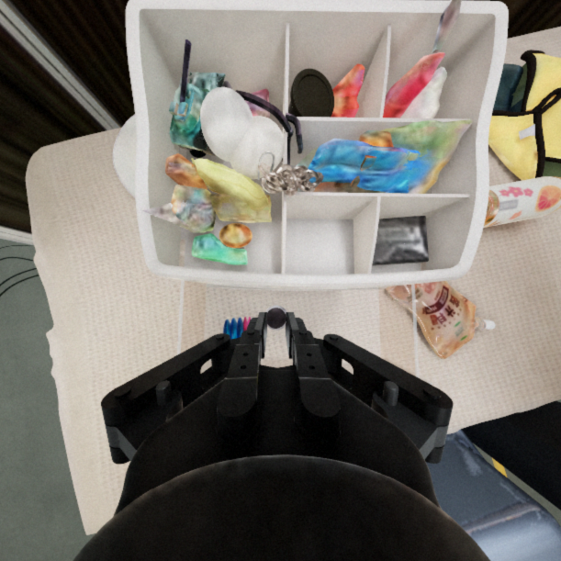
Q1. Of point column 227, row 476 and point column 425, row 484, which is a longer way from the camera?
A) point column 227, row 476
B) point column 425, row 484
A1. B

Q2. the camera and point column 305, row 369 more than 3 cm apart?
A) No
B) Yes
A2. B

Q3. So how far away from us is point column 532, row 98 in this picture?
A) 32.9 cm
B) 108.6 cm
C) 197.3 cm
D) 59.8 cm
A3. A

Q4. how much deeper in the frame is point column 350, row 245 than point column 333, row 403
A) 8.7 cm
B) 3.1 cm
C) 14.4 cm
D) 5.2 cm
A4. A

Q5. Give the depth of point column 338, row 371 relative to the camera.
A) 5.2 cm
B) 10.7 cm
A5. B

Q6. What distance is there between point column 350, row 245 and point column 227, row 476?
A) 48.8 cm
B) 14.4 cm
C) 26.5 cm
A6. B

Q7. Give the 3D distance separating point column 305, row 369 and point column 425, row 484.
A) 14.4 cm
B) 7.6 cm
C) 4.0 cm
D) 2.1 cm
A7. C

